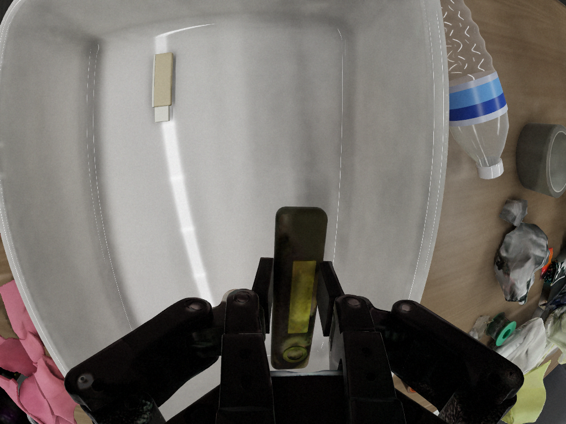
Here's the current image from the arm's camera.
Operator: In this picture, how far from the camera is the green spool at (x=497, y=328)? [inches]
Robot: 10.9
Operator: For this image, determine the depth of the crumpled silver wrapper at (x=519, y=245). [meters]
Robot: 0.216
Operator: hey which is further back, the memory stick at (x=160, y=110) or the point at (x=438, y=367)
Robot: memory stick at (x=160, y=110)
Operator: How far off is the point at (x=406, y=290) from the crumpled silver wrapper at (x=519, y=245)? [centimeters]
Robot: 22.7
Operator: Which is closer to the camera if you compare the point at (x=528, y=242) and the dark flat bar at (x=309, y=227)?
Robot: dark flat bar at (x=309, y=227)
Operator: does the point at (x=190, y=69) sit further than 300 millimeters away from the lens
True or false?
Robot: false
